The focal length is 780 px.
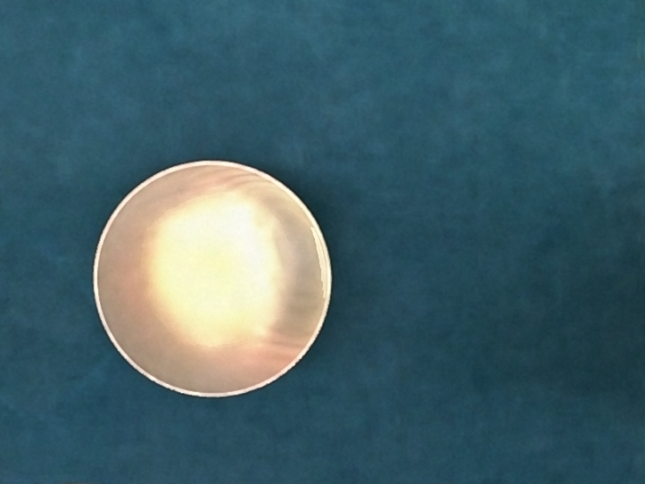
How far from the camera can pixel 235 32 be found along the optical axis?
42.9 centimetres

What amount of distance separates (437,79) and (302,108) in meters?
0.076

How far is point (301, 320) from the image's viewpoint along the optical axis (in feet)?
1.360

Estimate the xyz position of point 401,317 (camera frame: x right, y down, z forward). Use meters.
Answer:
(0.045, 0.043, 0.449)

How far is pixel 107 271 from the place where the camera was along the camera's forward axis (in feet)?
1.290

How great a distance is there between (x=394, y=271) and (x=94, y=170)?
0.178m

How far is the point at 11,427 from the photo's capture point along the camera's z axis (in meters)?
0.442

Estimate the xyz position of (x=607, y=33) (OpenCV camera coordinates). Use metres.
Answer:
(0.157, -0.115, 0.441)

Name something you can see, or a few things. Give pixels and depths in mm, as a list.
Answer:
- cream bowl (184, 292): 435 mm

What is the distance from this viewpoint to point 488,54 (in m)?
0.438

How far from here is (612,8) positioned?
440mm

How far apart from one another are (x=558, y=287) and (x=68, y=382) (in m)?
0.285

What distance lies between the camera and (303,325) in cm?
40.8

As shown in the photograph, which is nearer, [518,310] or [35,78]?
[35,78]

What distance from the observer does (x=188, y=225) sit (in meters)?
0.430

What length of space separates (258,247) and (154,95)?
0.102 m
